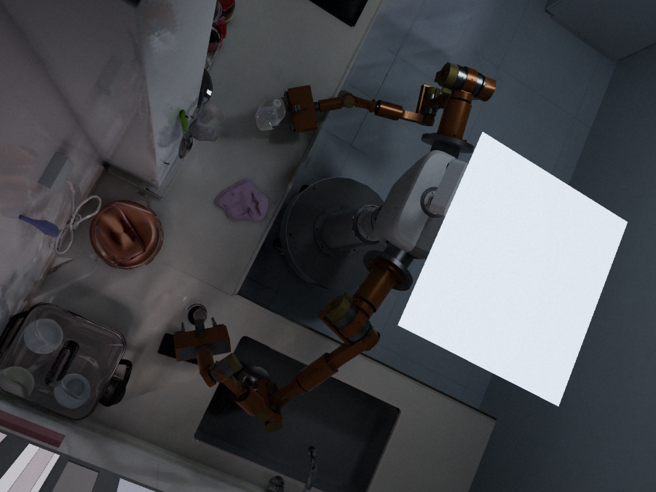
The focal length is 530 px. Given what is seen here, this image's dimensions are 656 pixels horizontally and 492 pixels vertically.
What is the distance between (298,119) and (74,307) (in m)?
1.014

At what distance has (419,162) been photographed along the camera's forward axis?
160.4cm

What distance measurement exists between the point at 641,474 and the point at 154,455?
1.807 meters

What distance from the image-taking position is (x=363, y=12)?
84.34 inches

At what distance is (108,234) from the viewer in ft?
5.412

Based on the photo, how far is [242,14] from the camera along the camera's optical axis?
6.563 ft

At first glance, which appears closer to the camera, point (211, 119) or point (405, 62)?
point (211, 119)

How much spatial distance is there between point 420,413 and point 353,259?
77.4 cm

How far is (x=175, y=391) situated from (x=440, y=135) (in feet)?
4.096

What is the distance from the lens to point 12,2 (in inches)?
27.71

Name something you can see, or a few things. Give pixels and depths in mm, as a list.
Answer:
- copper coloured pot [127, 227]: 1666 mm
- clear plastic bottle [265, 119]: 1851 mm
- pink cloth [238, 197]: 1959 mm
- dark rectangular lidded appliance [119, 391]: 1710 mm

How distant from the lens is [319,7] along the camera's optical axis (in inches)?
82.25

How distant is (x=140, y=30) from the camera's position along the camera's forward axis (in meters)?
0.606

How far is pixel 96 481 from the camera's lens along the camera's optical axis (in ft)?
4.574

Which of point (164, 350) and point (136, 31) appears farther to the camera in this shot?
point (164, 350)

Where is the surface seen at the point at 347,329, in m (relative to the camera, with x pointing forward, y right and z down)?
(1.499, 0.055, 0.233)

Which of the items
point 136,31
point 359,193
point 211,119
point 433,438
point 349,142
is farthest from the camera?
point 349,142

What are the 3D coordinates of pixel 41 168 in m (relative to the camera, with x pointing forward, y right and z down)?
(1.217, -0.663, -0.180)
